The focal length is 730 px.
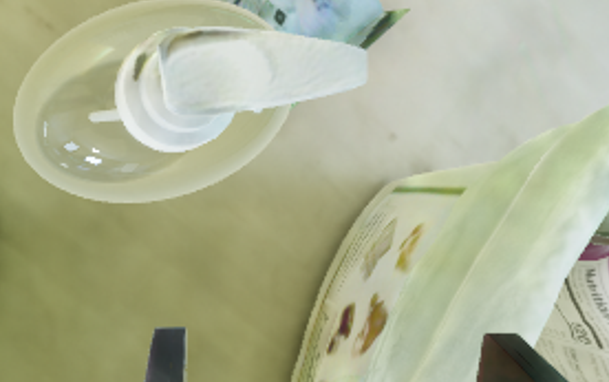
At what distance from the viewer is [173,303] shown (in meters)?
0.413

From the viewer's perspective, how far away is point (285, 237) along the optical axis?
43.3cm

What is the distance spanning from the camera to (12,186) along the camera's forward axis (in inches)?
15.01

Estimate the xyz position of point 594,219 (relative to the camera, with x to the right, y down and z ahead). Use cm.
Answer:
(8.8, 1.0, 24.6)

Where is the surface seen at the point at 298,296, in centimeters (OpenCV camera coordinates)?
(-0.4, 6.3, 43.7)

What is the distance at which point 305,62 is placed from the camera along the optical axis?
6.08 inches

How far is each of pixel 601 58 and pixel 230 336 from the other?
28.1 cm

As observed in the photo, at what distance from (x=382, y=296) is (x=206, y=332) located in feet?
0.397

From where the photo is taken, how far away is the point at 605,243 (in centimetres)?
33.8

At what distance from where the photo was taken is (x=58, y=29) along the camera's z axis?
38.6 centimetres

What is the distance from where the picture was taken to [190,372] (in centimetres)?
41.8

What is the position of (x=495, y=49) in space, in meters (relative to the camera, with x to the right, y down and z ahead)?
(0.109, -0.081, 0.469)

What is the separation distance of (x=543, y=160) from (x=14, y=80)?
0.864 feet

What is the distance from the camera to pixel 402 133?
45.3cm

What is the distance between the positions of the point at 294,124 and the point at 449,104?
0.312 ft

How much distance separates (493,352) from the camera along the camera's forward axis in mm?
160
